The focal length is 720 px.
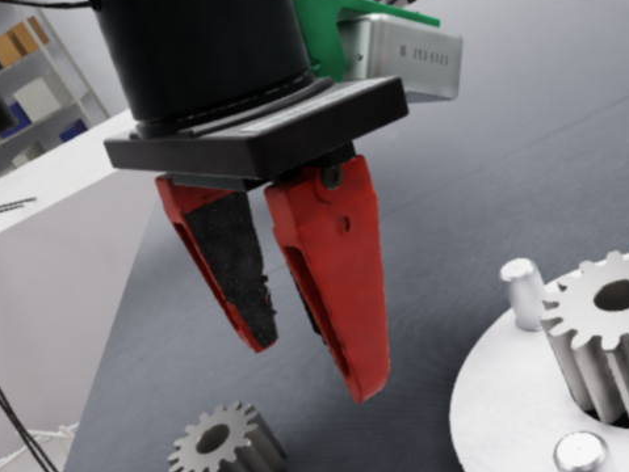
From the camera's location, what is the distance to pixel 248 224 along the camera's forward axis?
0.270m

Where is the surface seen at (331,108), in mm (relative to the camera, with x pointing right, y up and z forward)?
(4, 32, 181)

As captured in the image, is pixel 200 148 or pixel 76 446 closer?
pixel 200 148

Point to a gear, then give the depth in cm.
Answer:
[234,471], 27.4 cm

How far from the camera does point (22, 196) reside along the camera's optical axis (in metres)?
1.778

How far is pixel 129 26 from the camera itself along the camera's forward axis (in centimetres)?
19.4

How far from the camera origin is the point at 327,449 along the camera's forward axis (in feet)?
0.953

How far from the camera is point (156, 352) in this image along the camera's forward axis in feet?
1.427

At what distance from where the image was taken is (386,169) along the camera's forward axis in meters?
0.506

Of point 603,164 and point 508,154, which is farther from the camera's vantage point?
point 508,154

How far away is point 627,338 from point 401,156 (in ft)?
1.041

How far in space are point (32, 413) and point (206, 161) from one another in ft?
4.817

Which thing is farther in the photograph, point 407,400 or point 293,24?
point 407,400

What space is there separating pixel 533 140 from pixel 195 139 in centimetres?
29.4

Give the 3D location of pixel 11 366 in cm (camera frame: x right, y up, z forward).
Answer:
(-61.2, -26.3, 145.0)

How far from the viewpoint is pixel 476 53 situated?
63.2 centimetres

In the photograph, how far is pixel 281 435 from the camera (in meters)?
0.311

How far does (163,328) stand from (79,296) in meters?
1.012
